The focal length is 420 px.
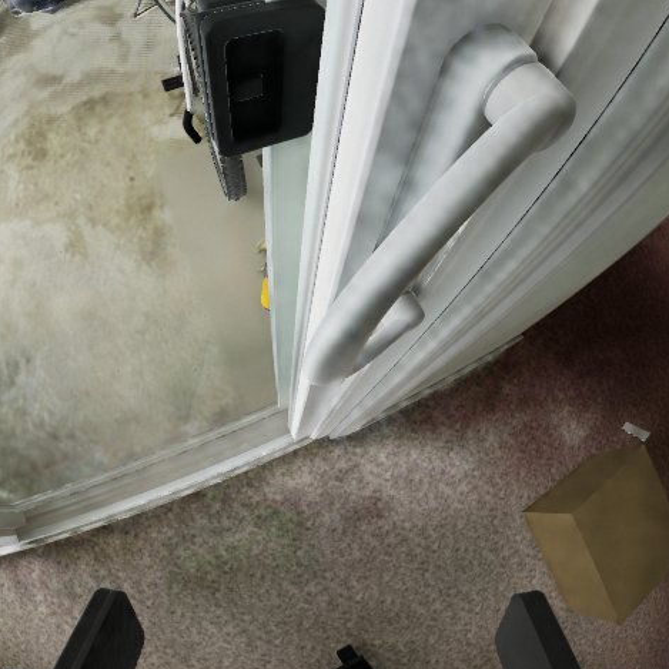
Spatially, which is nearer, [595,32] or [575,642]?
[595,32]

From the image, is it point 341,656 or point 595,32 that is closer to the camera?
point 595,32

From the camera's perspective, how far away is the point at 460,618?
0.97 metres

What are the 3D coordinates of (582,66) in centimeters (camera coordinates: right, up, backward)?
(7.3, 7.6, -9.1)

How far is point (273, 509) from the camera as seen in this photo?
1028 mm

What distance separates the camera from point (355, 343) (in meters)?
0.12

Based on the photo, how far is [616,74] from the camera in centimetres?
10.1

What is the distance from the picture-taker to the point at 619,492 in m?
0.88

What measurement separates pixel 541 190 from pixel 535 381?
47.59 inches

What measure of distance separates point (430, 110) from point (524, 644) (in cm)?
13.8

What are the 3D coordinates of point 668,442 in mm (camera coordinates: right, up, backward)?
(1239, -436, -1205)

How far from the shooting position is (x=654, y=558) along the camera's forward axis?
824 millimetres

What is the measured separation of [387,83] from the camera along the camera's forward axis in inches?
3.78

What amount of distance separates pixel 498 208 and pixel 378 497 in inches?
40.43

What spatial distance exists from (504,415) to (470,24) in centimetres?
123.8

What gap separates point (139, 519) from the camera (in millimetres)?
969

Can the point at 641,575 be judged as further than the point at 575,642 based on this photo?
No
